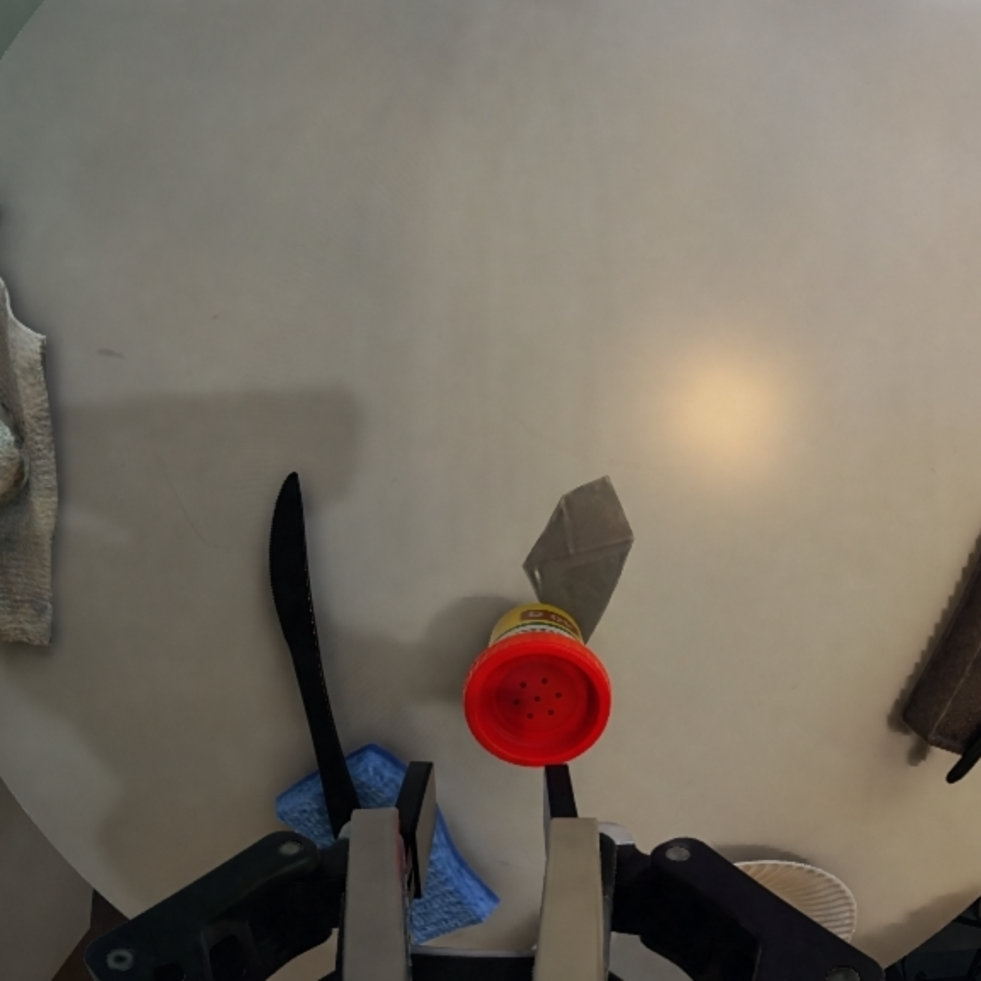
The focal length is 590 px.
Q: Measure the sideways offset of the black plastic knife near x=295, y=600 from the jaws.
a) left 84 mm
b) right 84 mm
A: a
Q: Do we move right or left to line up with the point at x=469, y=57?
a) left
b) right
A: a
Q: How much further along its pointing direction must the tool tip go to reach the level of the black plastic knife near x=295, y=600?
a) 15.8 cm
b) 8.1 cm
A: b
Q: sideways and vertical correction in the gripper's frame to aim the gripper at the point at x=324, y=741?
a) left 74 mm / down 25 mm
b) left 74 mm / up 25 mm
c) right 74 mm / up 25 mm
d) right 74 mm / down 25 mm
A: a
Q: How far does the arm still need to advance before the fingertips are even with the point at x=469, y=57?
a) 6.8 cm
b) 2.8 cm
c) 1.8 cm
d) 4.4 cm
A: a
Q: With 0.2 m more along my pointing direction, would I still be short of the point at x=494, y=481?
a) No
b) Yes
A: a
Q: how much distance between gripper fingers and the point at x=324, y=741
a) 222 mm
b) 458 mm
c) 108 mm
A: c
